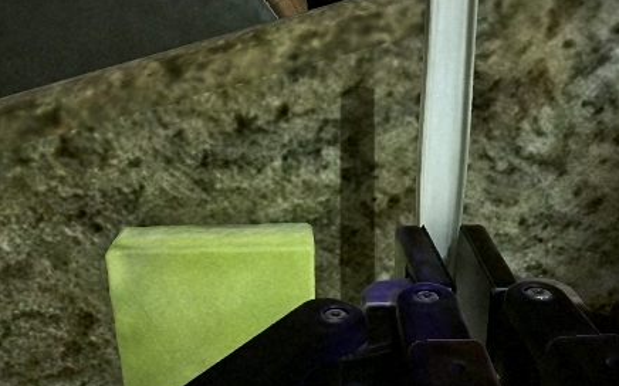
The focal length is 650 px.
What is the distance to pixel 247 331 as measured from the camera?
0.720 feet

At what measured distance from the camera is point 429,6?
0.14 meters

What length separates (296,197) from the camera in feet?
0.75

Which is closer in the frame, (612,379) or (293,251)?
(612,379)

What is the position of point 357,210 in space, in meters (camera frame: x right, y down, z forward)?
(0.017, 0.006, 0.229)

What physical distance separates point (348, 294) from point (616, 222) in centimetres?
10.0

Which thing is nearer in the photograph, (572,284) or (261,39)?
(261,39)

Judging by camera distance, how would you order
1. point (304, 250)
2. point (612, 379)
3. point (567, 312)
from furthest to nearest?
point (304, 250), point (567, 312), point (612, 379)

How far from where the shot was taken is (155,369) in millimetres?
224

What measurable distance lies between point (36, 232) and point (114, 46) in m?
0.33

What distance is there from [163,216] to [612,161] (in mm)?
158

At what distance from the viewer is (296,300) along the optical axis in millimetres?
216

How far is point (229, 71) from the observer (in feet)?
0.70

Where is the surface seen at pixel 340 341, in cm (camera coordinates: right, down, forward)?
(0.5, 2.6, 11.2)

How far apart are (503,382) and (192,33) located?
45.8 cm

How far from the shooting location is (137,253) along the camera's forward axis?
0.21m

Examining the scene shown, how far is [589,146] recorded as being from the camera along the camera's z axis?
0.22 metres
